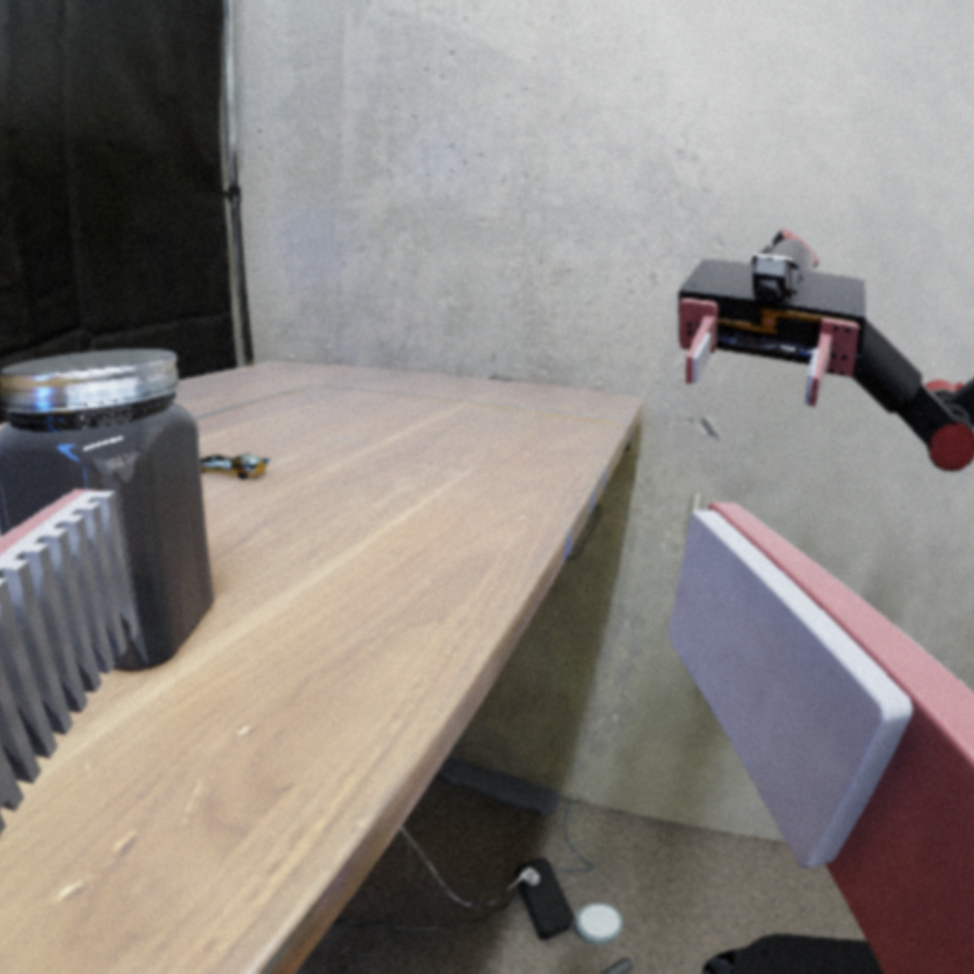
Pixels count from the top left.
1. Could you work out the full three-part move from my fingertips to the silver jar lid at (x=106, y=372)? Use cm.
left 11.8, up 0.5 and forward 15.3
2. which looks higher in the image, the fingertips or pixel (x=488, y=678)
The fingertips
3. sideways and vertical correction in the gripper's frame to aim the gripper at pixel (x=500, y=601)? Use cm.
right 4.4 and down 12.9
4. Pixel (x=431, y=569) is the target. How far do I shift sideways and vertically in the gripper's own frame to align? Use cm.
right 0.8 and down 12.9
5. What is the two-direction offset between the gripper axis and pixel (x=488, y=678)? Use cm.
right 3.4 and down 14.2
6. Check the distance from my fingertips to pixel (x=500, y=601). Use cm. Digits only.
26.2
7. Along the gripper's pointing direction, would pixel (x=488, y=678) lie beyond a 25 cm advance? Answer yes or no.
No
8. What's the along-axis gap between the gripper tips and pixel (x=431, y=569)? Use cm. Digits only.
26.2
